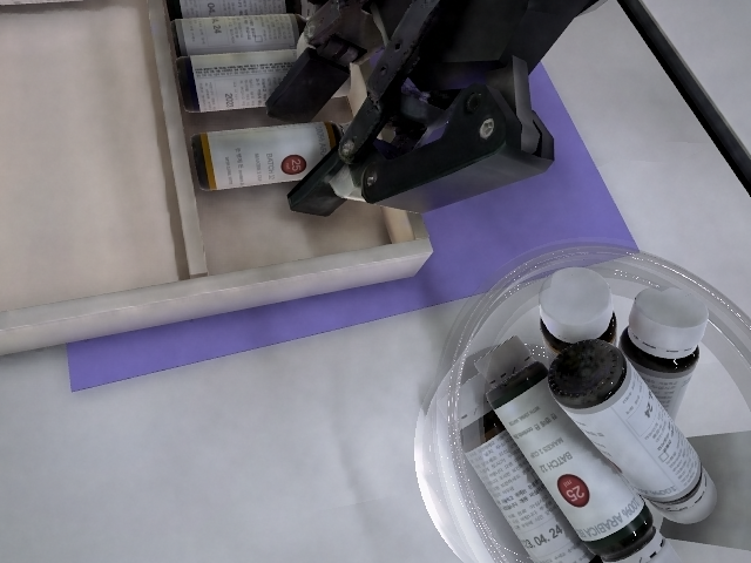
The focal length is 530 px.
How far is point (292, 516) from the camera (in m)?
0.191
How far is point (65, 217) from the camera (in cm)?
21.9
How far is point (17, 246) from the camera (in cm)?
21.0
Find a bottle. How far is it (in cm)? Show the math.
Location: (218, 163)
Edges: (266, 126), (271, 182)
Size in pixels = sqrt((271 - 266)**2 + (182 - 126)**2) = 56 px
Physical size ~ 2.4 cm
Depth = focal length * physical size / size in pixels = 530 * 2.4 / 56 = 22.7 cm
